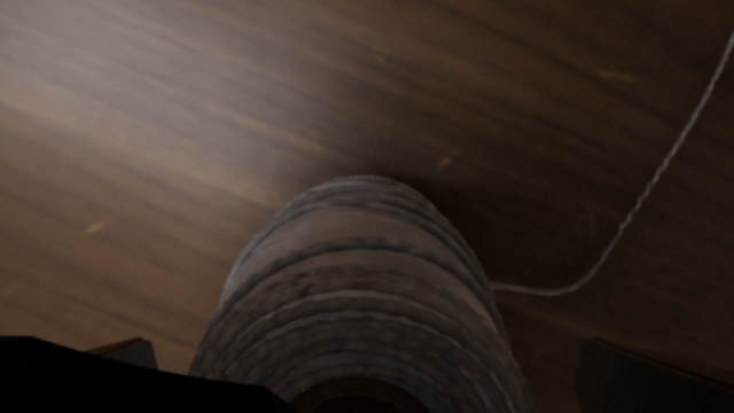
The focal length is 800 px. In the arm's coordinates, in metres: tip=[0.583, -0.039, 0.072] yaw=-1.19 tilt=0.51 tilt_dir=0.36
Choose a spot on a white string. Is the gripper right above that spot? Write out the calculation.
White string: pixel (726, 57)
Spot straight below the gripper: (364, 264)
Gap right in the picture ≈ 0.087 m
Gap up in the picture ≈ 0.051 m
Picture right, in the arm's axes = (cos(yaw), sin(yaw)) = (cos(-1.19), sin(-1.19)) = (0.372, -0.928)
Picture up, in the arm's axes = (-sin(yaw), cos(yaw)) = (0.928, 0.372)
Move = gap right × picture right + gap up × picture up = 0.087 × (0.372, -0.928) + 0.051 × (0.928, 0.372) = (0.080, -0.062) m
Target = tip + move = (0.583, -0.039) + (0.080, -0.062) = (0.663, -0.101) m
Length of the move = √(0.080² + (-0.062)²) = 0.101 m
Lined up (within 0.02 m)? 0.101 ≥ 0.02, so no
